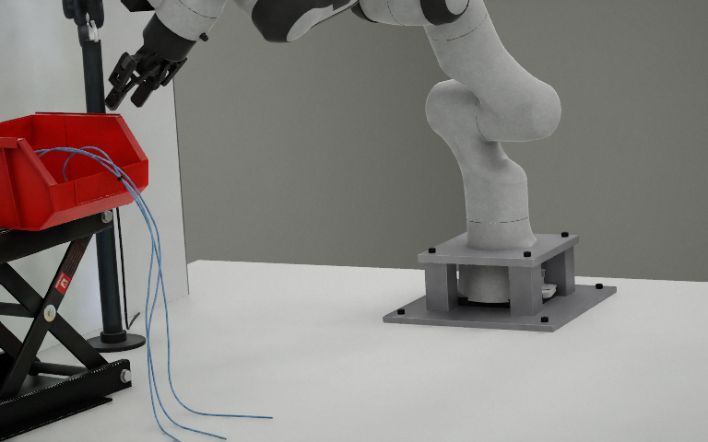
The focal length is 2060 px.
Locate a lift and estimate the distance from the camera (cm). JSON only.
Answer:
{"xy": [47, 396], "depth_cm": 310.3}

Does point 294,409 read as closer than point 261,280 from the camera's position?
Yes

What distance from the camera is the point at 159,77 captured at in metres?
3.106

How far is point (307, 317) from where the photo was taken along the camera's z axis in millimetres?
3683

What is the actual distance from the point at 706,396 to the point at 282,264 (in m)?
1.347

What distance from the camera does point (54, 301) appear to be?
3.135 m

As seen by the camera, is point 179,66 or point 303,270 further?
point 303,270

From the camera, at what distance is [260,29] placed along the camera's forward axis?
3031 mm

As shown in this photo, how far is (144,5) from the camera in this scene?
10.022 ft

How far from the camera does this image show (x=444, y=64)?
11.512ft

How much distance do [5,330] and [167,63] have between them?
531 millimetres

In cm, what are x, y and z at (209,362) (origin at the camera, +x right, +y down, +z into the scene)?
(-23.8, 23.3, 339.1)

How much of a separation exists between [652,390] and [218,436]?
651mm

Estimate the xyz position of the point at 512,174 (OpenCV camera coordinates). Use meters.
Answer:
(0.276, -0.081, 3.588)

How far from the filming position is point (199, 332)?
3.609 m

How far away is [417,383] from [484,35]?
64.9cm

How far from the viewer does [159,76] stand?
3104 mm

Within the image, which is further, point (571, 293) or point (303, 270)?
point (303, 270)
